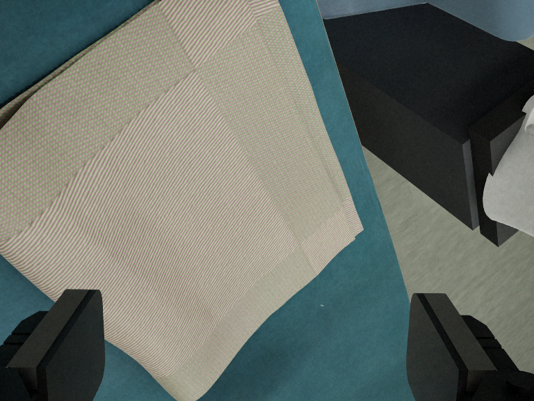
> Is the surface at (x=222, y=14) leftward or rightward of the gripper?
Left, no doubt.
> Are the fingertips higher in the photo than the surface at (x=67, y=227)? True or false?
False.
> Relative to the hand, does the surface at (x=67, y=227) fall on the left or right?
Left.
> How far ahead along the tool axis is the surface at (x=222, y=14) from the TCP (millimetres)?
The surface at (x=222, y=14) is 289 millimetres ahead.
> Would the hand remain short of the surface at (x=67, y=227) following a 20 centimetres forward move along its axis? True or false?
True
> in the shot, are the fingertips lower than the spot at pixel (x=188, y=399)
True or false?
False.
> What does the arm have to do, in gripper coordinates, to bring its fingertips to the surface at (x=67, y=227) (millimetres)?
The gripper should go 118 millimetres to the left, 52 millimetres down and 249 millimetres forward.
